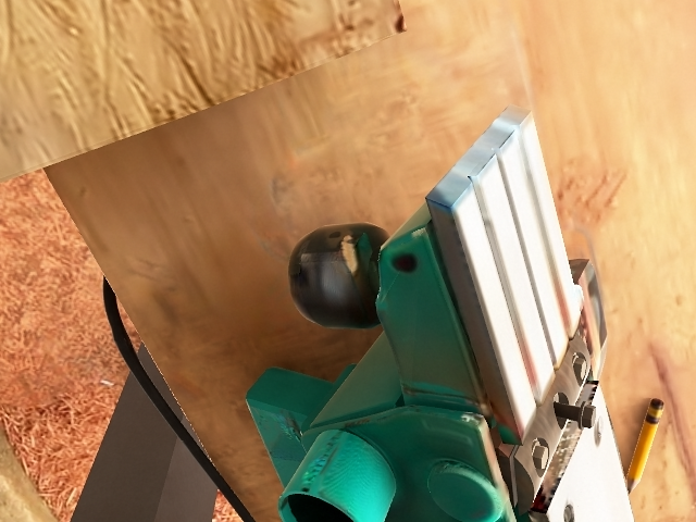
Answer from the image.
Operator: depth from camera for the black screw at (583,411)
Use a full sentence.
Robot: The depth at the black screw at (583,411) is 298 millimetres.
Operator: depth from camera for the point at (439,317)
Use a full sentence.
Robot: The depth at the point at (439,317) is 258 millimetres.
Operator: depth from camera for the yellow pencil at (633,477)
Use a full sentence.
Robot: The depth at the yellow pencil at (633,477) is 436 millimetres.
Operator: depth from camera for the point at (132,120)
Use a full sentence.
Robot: The depth at the point at (132,120) is 286 millimetres.
